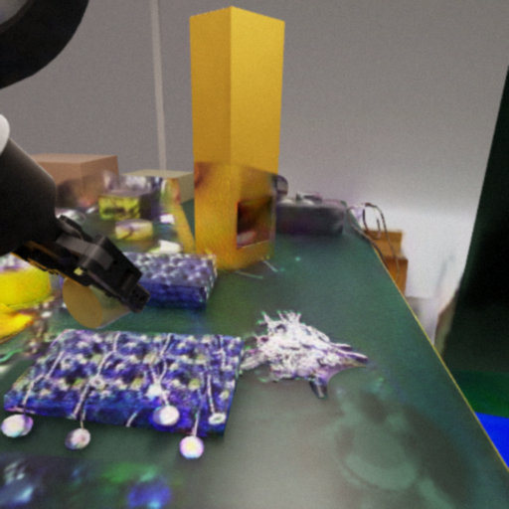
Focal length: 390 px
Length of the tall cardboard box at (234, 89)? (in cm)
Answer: 40.8
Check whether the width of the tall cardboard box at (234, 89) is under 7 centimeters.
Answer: no
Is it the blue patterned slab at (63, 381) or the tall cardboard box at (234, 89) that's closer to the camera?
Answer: blue patterned slab
